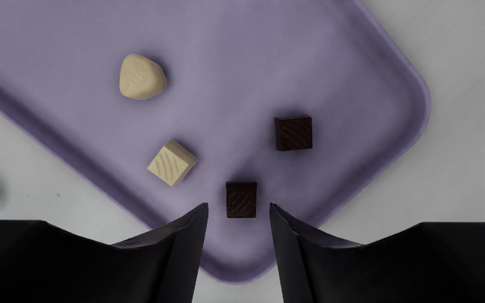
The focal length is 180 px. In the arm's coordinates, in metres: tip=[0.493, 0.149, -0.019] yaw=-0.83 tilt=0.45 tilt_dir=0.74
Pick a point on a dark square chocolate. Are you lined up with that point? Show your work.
Dark square chocolate: at (245, 198)
Spot straight below the gripper: (239, 198)
Offset right in the picture ≈ 0.006 m
Offset up in the picture ≈ -0.001 m
Picture right, in the arm's axes = (cos(yaw), sin(yaw)) = (cos(-0.83), sin(-0.83)) = (0.675, -0.738)
Picture up, in the arm's axes = (-sin(yaw), cos(yaw)) = (0.738, 0.675)
Move = offset right × picture right + offset up × picture up = 0.006 × (0.675, -0.738) + (-0.001) × (0.738, 0.675) = (0.003, -0.005) m
Goal = tip + move = (0.493, 0.149) + (0.003, -0.005) = (0.496, 0.144) m
Length of the move = √(0.003² + (-0.005)²) = 0.006 m
Lined up (within 0.02 m)? 0.006 < 0.02, so yes
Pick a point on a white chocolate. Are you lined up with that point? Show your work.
White chocolate: at (153, 79)
Spot straight below the gripper: (239, 198)
Offset right in the picture ≈ -0.057 m
Offset up in the picture ≈ 0.085 m
Picture right, in the arm's axes = (cos(yaw), sin(yaw)) = (cos(-0.83), sin(-0.83)) = (0.675, -0.738)
Picture up, in the arm's axes = (-sin(yaw), cos(yaw)) = (0.738, 0.675)
Move = offset right × picture right + offset up × picture up = -0.057 × (0.675, -0.738) + 0.085 × (0.738, 0.675) = (0.024, 0.099) m
Goal = tip + move = (0.493, 0.149) + (0.024, 0.099) = (0.517, 0.248) m
Length of the move = √(0.024² + 0.099²) = 0.102 m
Lined up (within 0.02 m)? 0.102 ≥ 0.02, so no
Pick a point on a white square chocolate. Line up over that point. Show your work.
White square chocolate: at (174, 163)
Spot straight below the gripper: (239, 198)
Offset right in the picture ≈ -0.046 m
Offset up in the picture ≈ 0.026 m
Picture right, in the arm's axes = (cos(yaw), sin(yaw)) = (cos(-0.83), sin(-0.83)) = (0.675, -0.738)
Picture up, in the arm's axes = (-sin(yaw), cos(yaw)) = (0.738, 0.675)
Move = offset right × picture right + offset up × picture up = -0.046 × (0.675, -0.738) + 0.026 × (0.738, 0.675) = (-0.012, 0.051) m
Goal = tip + move = (0.493, 0.149) + (-0.012, 0.051) = (0.481, 0.200) m
Length of the move = √((-0.012)² + 0.051²) = 0.052 m
Lined up before moving (within 0.02 m)? 0.052 ≥ 0.02, so no
